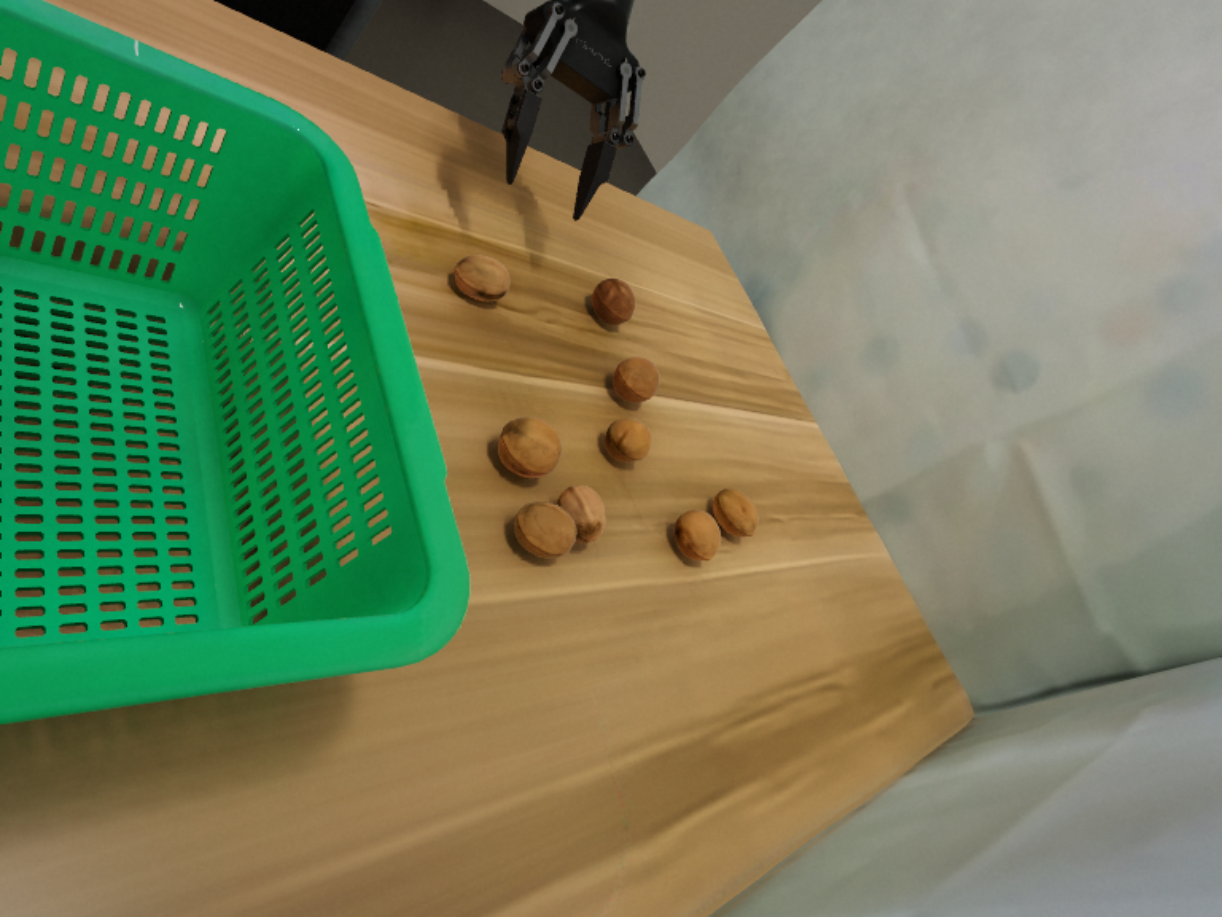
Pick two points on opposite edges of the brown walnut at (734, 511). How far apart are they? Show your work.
Real size: about 4.0 cm
Edge pixels: (716, 493), (753, 531)
Apparent size = sqrt((753 - 716)^2 + (531 - 493)^2) = 53 px
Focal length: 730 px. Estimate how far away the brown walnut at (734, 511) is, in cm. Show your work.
Depth = focal length * real size / apparent size = 730 * 4.0 / 53 = 55.1 cm
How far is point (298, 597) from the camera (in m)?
0.268
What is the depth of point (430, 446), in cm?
26.4
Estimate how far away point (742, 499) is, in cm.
54.9
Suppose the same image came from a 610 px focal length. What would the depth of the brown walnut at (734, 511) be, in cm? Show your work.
Depth = focal length * real size / apparent size = 610 * 4.0 / 53 = 46.0 cm
